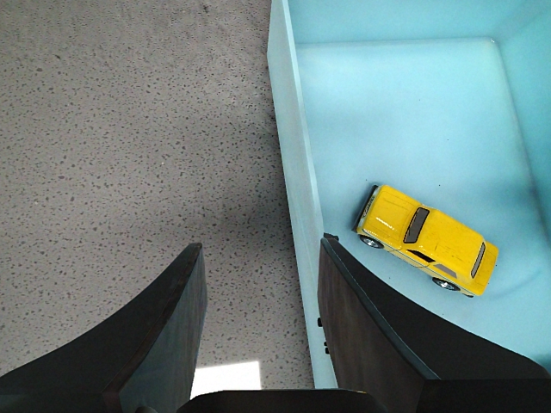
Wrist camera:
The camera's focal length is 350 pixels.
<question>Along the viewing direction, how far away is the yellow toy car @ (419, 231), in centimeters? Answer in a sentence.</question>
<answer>The yellow toy car @ (419, 231) is at a depth of 24.5 centimeters.</answer>
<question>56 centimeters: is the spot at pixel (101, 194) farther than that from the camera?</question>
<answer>No.</answer>
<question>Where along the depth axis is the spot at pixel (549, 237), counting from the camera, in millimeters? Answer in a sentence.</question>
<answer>The spot at pixel (549, 237) is at a depth of 300 millimeters.</answer>
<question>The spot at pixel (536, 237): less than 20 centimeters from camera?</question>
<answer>No.</answer>
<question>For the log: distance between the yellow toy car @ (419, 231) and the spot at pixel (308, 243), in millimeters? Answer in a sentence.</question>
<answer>The estimated distance from the spot at pixel (308, 243) to the yellow toy car @ (419, 231) is 88 millimeters.</answer>
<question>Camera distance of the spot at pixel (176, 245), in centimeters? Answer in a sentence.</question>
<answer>The estimated depth of the spot at pixel (176, 245) from the camera is 25.5 centimeters.</answer>
